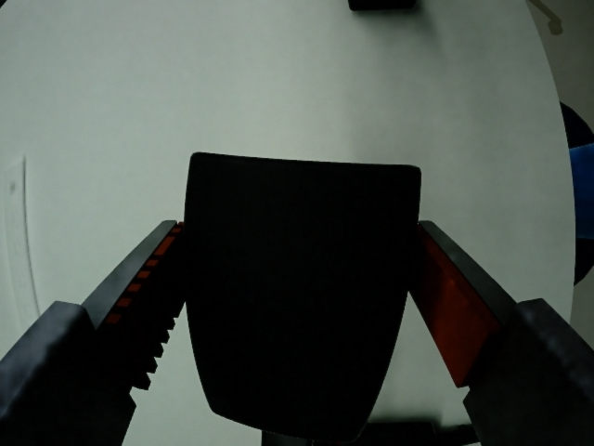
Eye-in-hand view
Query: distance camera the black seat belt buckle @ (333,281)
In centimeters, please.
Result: 5.6 cm or so.
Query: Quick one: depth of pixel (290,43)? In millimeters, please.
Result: It's roughly 206 mm from the lens.
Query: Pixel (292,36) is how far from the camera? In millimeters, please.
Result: It's 206 mm away.
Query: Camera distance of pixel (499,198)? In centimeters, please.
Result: 18.1 cm or so.
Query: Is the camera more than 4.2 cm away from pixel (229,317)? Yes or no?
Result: Yes
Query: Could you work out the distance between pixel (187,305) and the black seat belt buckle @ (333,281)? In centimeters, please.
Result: They're about 3.4 cm apart.
